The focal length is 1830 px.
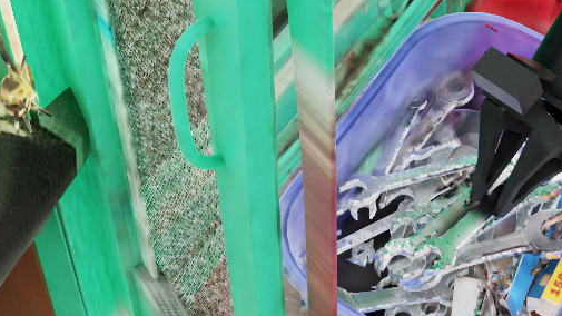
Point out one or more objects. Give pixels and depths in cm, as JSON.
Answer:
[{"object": "big wrench", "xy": [558, 249], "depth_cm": 136.9}]

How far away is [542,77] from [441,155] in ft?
0.699

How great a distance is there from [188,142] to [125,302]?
0.423 m

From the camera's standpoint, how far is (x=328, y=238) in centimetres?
85.8

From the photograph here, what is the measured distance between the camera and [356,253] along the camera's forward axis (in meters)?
1.423

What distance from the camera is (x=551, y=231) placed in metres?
1.414

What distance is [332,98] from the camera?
0.776 meters

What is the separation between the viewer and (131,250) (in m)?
1.162

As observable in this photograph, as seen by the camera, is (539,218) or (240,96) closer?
(240,96)

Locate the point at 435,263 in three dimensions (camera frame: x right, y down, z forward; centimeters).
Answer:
(11.5, 7.8, 136.3)

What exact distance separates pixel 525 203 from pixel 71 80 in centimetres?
47.0

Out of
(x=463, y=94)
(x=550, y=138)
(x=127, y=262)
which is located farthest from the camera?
(x=463, y=94)

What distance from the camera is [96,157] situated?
1.093 metres

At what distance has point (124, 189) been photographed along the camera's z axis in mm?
1117

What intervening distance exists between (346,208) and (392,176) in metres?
0.045

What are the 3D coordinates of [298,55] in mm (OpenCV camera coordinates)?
(8, -44, 782)

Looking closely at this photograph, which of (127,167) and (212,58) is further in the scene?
(127,167)

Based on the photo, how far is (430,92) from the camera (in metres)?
1.498
